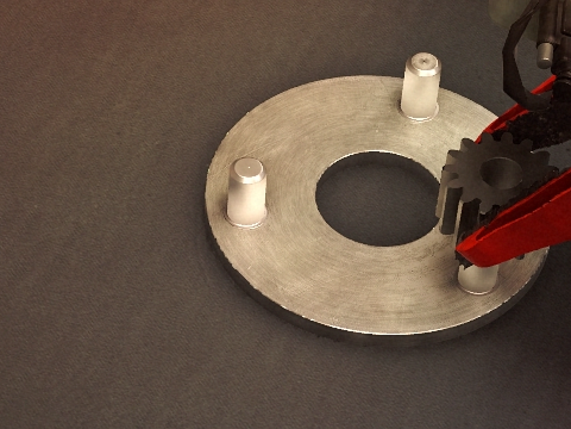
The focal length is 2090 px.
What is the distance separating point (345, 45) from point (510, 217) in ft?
0.603

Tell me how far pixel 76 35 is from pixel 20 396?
192 mm

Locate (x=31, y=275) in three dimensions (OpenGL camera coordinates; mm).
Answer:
(-97, -23, -797)

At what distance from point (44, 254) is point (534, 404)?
196 mm

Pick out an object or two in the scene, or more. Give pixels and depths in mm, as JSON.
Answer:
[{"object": "silver carrier plate", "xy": [370, 285], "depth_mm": 792}]

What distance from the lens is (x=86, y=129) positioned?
850mm

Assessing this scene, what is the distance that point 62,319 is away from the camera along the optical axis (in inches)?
30.83

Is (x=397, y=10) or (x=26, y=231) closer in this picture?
(x=26, y=231)

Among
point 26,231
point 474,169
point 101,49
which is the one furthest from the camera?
point 101,49

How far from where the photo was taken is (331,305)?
0.784 meters

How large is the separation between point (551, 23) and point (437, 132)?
0.657ft

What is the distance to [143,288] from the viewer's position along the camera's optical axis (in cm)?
79.5

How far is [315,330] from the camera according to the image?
0.782 metres

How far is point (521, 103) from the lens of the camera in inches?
24.56

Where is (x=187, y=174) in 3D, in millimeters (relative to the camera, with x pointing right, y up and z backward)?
(-39, 16, -836)

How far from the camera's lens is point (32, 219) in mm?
816

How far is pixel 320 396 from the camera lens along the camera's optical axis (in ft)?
2.512

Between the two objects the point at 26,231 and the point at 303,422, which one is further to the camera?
the point at 26,231
